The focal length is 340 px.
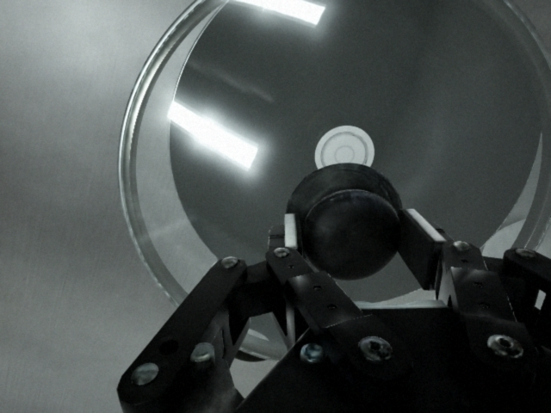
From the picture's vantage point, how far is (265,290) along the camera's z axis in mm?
118

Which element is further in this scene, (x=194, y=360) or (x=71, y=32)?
(x=71, y=32)

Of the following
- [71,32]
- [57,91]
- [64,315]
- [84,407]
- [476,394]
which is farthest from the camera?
[84,407]

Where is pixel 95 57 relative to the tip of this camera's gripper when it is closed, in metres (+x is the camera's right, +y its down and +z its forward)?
(-0.192, -0.141, 0.131)

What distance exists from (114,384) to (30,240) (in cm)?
23.3

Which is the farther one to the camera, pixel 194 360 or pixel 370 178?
pixel 370 178

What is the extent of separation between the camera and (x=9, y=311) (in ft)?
1.381

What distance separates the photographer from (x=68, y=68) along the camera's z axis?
0.305 metres

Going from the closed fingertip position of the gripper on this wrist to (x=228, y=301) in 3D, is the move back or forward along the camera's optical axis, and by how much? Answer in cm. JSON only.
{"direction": "back", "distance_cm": 6.7}

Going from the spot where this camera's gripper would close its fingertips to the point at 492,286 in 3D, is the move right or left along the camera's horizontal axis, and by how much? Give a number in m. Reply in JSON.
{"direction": "right", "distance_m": 0.023}

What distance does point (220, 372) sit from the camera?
0.083 m

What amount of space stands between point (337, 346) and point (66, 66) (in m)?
0.341

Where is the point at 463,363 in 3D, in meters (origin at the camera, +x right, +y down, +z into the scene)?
(0.040, 0.034, 0.074)

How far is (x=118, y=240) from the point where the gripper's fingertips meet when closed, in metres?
0.295

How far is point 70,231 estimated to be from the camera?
374 millimetres

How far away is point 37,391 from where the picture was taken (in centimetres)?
48.1

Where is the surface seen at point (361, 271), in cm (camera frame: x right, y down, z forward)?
(3.9, 2.9, 15.5)

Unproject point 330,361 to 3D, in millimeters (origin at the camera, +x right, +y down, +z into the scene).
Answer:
(12, 35, 78)

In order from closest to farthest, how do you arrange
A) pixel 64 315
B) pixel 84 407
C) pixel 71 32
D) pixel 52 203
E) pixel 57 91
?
pixel 71 32 → pixel 57 91 → pixel 52 203 → pixel 64 315 → pixel 84 407

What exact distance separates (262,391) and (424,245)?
0.090m

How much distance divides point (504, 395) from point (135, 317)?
430mm

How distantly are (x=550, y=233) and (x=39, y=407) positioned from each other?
68.0cm

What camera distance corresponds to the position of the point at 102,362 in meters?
0.456

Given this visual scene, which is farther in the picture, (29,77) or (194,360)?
(29,77)

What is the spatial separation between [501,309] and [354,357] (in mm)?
42

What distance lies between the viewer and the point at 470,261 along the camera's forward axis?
0.112m

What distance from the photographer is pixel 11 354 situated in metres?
0.452
